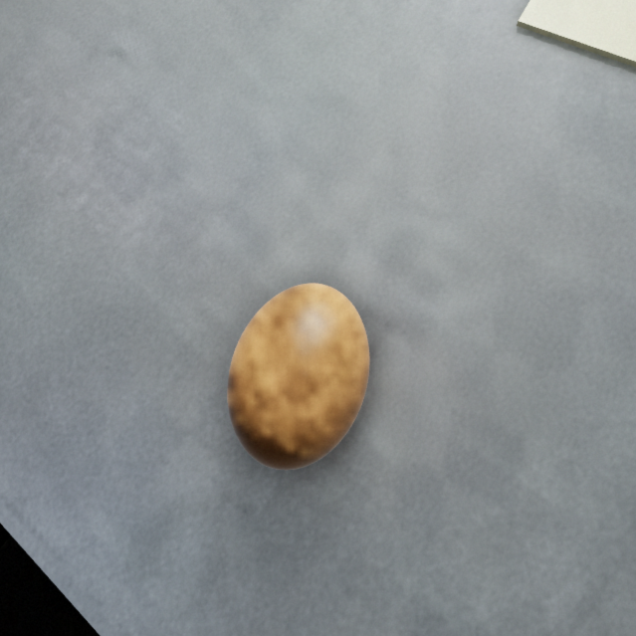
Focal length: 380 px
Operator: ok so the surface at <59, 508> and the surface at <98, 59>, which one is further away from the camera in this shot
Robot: It would be the surface at <98, 59>.
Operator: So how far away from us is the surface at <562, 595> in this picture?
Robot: Roughly 11.5 centimetres.
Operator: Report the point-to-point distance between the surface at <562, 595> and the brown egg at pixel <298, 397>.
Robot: About 11.0 centimetres.
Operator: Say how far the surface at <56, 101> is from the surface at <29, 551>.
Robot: Around 20.2 centimetres.
